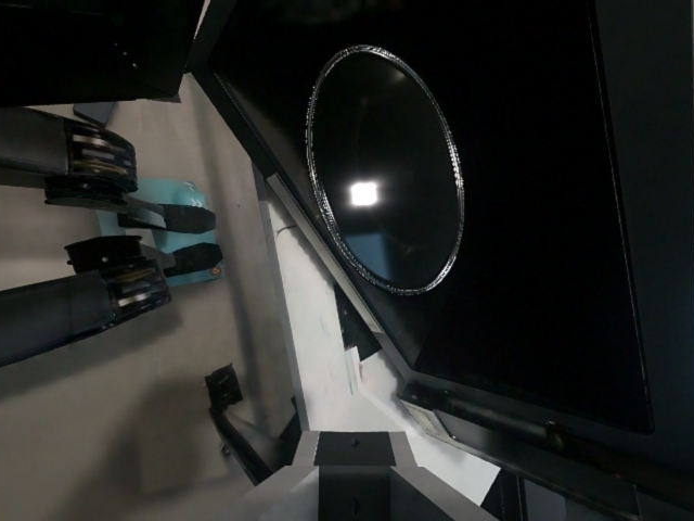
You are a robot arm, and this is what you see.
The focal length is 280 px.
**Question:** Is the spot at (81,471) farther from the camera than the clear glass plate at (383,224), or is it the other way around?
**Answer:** The spot at (81,471).

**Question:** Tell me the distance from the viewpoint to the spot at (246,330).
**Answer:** 107.0 cm.

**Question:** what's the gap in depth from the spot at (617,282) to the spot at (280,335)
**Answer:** 80.9 cm.

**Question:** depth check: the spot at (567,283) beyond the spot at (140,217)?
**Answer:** No.

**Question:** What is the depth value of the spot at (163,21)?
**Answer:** 17.1 cm.

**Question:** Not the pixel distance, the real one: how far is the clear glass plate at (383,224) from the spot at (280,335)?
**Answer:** 90.9 cm.

